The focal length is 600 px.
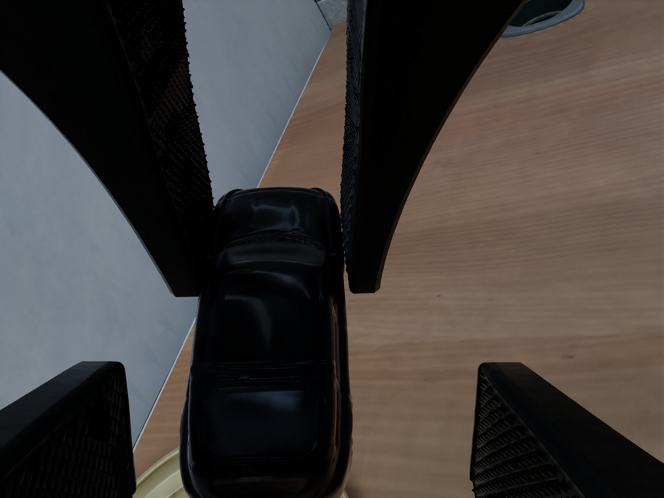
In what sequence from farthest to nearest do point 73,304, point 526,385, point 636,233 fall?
point 73,304
point 636,233
point 526,385

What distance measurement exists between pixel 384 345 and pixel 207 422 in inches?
9.57

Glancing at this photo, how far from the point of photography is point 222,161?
0.47m

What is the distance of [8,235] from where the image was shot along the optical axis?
31.3cm

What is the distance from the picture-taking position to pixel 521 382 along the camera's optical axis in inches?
2.99

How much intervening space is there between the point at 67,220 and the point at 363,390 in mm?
194

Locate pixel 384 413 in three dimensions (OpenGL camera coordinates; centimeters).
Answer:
(2.6, -8.2, -29.7)

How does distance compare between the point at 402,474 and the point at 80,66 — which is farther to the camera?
the point at 402,474

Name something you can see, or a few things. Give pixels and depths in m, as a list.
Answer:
- black toy car [287, 329]: 0.095 m

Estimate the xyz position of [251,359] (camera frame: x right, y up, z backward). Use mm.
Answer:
(-12, -17, -91)

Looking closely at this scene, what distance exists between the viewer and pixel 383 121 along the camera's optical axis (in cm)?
8.6

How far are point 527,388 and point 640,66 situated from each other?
372 mm

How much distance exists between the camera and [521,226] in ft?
1.10

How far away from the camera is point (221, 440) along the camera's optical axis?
87 millimetres

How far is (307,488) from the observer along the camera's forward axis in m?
0.09

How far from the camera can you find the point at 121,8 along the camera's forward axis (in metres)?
0.08

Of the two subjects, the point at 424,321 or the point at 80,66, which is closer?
the point at 80,66

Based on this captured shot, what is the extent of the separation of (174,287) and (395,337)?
0.744 feet
